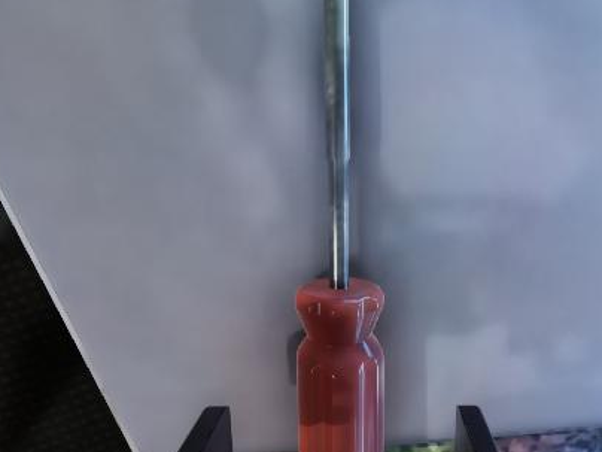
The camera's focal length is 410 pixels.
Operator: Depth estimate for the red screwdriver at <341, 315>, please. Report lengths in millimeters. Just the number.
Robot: 121
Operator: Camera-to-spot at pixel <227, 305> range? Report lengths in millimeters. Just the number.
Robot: 152
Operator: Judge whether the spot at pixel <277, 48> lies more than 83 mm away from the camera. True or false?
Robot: True
